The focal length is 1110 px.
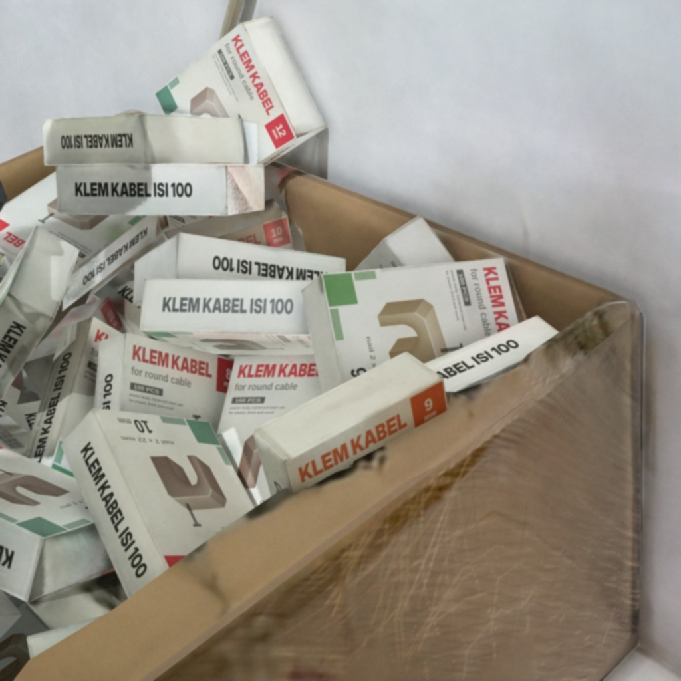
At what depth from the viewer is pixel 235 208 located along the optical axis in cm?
55.1

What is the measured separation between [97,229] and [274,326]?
198mm

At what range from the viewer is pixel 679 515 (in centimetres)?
50.9

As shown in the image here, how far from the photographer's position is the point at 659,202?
1.426 feet

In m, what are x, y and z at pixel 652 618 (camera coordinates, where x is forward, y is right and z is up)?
(0.560, 0.157, -0.140)

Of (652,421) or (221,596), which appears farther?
(652,421)

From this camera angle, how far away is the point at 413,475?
1.288ft

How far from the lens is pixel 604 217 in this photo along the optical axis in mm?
461

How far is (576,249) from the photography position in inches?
19.01

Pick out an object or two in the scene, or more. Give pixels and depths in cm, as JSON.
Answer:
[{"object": "small white box", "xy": [223, 88], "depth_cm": 59.2}]

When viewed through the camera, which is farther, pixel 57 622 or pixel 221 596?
pixel 57 622

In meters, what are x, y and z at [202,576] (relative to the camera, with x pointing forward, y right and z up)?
(0.361, -0.045, -0.077)

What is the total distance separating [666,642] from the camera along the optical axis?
0.560 m

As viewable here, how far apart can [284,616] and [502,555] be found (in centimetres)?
11.6

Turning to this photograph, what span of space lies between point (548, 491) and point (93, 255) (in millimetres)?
306

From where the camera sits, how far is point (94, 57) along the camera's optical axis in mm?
772

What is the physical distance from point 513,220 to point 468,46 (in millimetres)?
81

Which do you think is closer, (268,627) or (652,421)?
(268,627)
